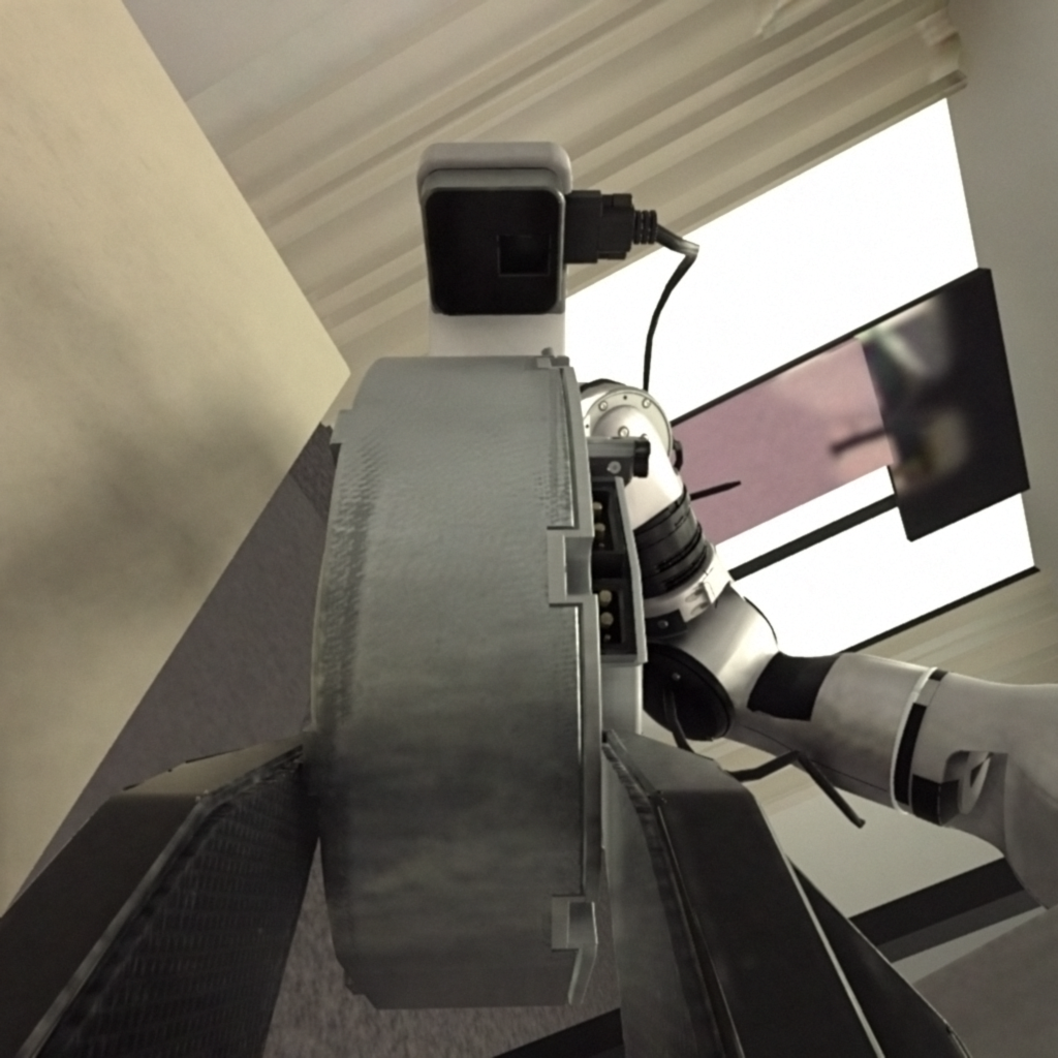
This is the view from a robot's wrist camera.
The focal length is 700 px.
Prompt: Longest side of the motor housing seen at (456, 760) — how long?
Response: About 79 mm.

